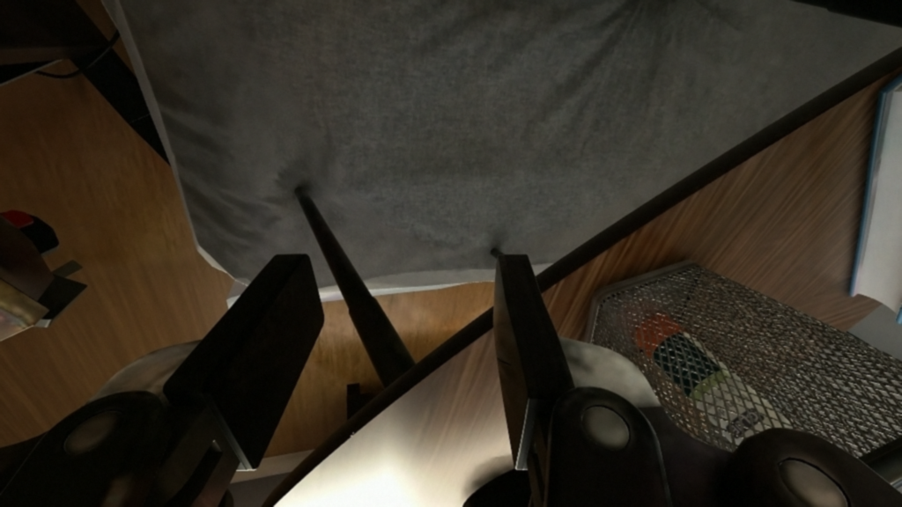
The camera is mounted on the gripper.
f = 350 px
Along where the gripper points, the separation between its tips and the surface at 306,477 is 3.5 cm.
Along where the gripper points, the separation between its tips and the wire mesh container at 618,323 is 8.9 cm.
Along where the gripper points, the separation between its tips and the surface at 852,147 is 12.3 cm.
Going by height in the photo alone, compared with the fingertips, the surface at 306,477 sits lower.
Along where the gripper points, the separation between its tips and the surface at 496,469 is 8.0 cm.
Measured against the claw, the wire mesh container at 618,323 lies right.
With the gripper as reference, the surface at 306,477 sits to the left.
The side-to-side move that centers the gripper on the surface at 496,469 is 4.8 cm right.
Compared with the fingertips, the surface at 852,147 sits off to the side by 23.1 cm right.
